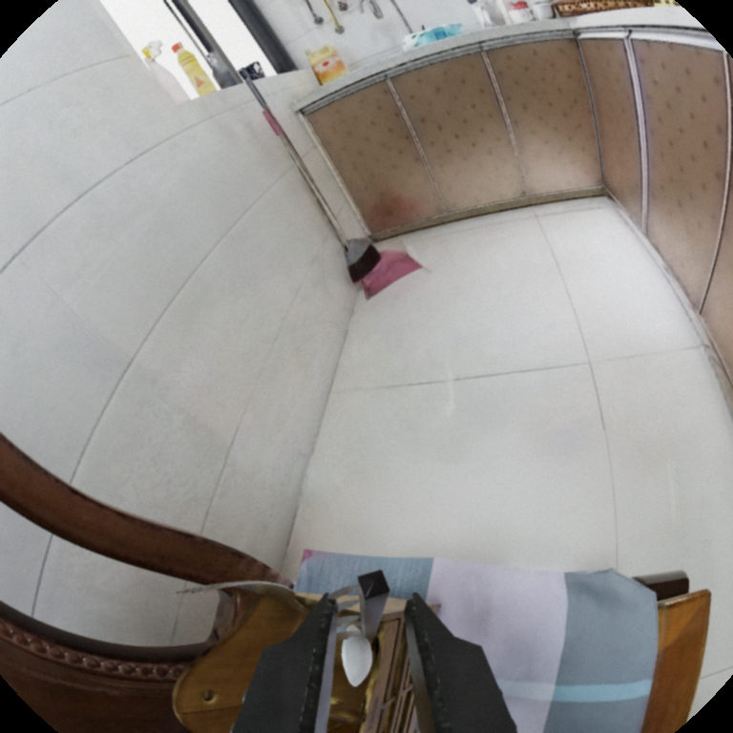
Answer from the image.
Operator: I want to know how far the yellow bottle near column 197, row 72 is from the camera. Round it.
Robot: 62 centimetres
Operator: What's the distance to the metal fork near column 283, row 594 from the camera position? Round it.
Robot: 15 centimetres
Operator: Which of these two is further from the camera: the spoon near column 351, row 651, the pink dustpan near column 385, row 265?
Robot: the pink dustpan
Operator: Distance, the metal fork near column 283, row 594 to the pink dustpan near column 385, row 265? Round it.
Robot: 140 centimetres
